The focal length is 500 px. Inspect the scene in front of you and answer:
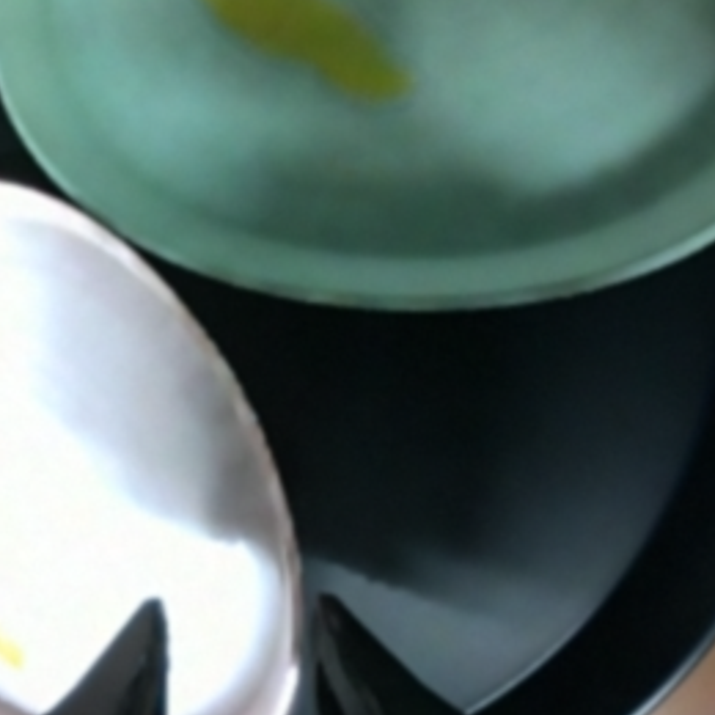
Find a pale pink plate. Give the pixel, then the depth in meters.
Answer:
(59, 433), 0.103 meters

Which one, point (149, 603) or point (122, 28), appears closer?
point (149, 603)

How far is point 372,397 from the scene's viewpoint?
0.098 metres

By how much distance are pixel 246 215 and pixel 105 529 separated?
0.080m

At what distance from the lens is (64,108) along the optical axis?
9.1 cm

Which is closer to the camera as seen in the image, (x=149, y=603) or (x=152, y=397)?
(x=149, y=603)

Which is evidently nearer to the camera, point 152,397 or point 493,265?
point 493,265

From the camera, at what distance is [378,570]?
3.97 inches

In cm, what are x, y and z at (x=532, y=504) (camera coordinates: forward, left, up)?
(9.6, -3.7, -2.8)

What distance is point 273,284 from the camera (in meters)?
0.075

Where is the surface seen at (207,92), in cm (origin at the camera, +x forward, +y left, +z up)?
(9.0, 2.7, 5.5)

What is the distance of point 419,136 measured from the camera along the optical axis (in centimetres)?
8.3

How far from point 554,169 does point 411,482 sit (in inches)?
2.53

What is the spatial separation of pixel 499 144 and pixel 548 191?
0.44 inches

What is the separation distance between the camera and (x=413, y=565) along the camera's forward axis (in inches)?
3.94

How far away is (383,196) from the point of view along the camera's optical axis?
0.088 meters

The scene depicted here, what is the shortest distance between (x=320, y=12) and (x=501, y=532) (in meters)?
0.107

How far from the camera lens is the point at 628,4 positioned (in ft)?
0.220
